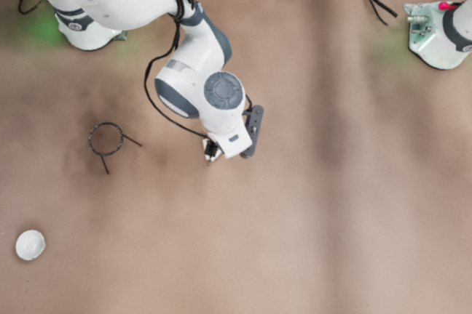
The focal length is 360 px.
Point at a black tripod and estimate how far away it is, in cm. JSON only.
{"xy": [111, 123], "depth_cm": 87.1}
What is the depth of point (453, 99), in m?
1.055
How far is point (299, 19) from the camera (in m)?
1.129
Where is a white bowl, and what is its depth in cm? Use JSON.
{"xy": [30, 244], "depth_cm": 89.2}
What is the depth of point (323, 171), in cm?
97.6
